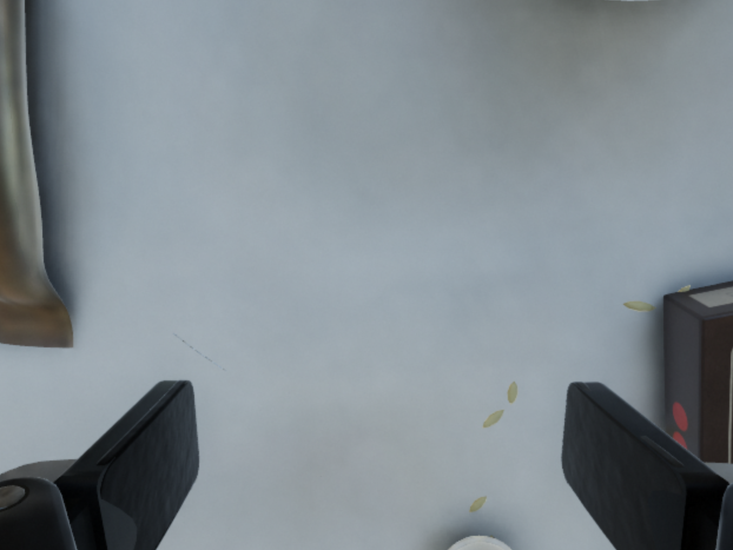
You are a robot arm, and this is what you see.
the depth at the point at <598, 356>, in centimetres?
16.0 centimetres
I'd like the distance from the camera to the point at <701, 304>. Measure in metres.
0.142 metres
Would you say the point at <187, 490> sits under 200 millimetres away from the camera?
Yes
